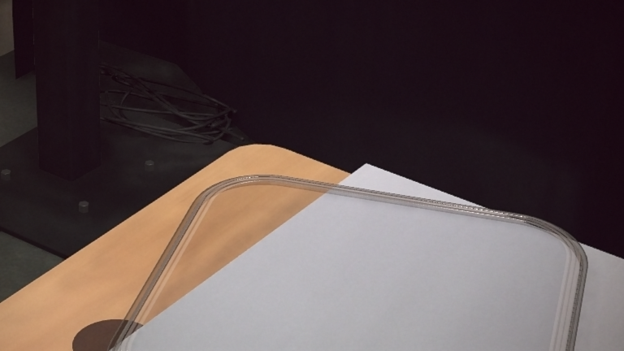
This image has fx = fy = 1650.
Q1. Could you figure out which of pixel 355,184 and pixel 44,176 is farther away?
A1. Pixel 44,176.

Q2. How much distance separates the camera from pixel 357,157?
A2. 2.15 m.

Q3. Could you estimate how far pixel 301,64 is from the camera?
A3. 2.20 m.

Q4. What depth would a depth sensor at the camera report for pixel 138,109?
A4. 2.36 m.

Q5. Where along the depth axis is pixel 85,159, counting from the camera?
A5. 2.23 m.

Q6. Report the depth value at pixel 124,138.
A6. 2.33 m.

